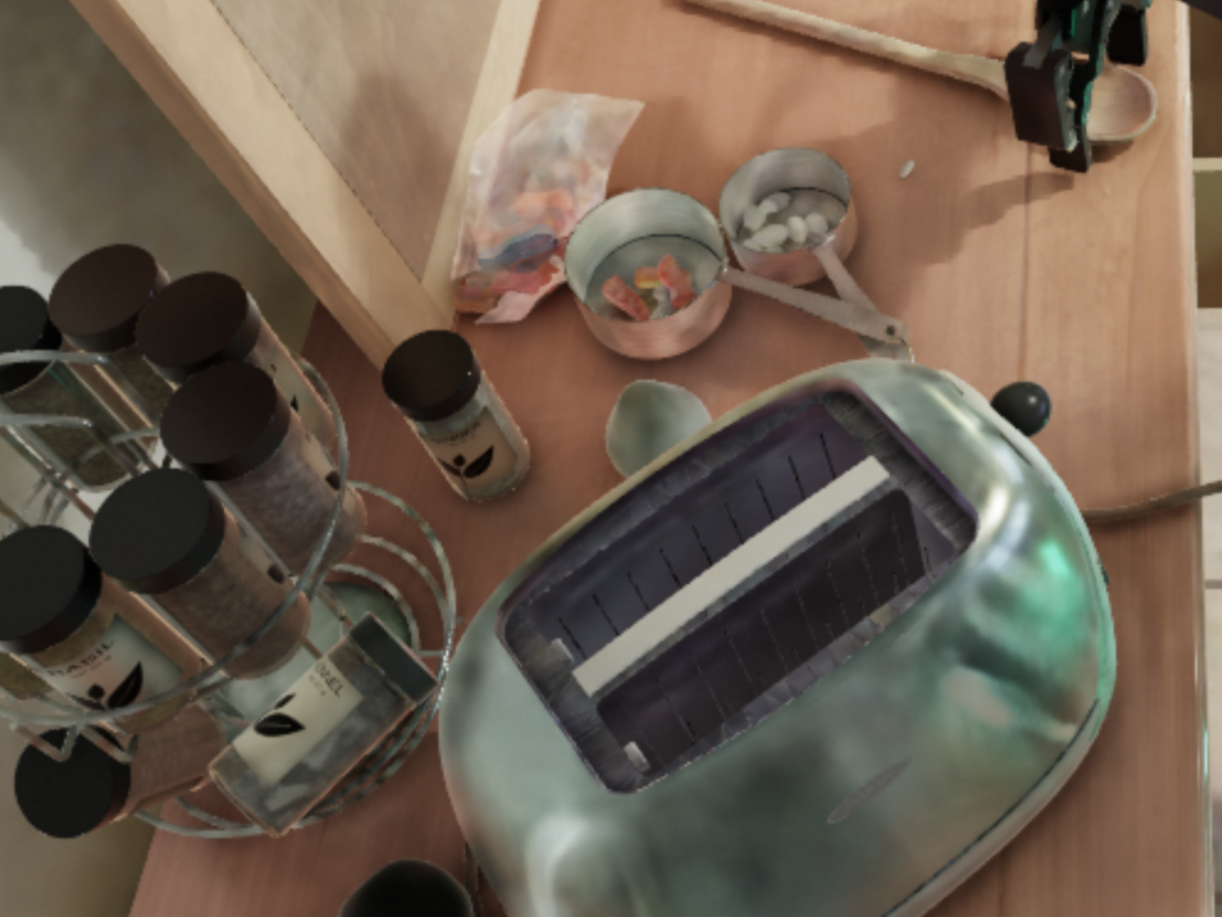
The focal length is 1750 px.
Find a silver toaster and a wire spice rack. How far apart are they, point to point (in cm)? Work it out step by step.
Silver toaster: pixel (912, 642), depth ≈ 59.8 cm
Wire spice rack: pixel (235, 693), depth ≈ 83.2 cm
Offset across the image ≈ 32.1 cm
Depth offset = 83.2 - 59.8 = 23.4 cm
Straight-line distance = √(offset across the image² + depth offset²) = √(32.1² + 23.4²) = 39.7 cm
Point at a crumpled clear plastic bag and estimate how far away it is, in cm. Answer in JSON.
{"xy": [513, 183], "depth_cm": 95.2}
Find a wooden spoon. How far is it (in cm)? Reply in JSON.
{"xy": [952, 67], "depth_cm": 97.7}
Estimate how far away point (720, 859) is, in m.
0.597
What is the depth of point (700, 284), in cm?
93.0
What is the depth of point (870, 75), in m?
1.000
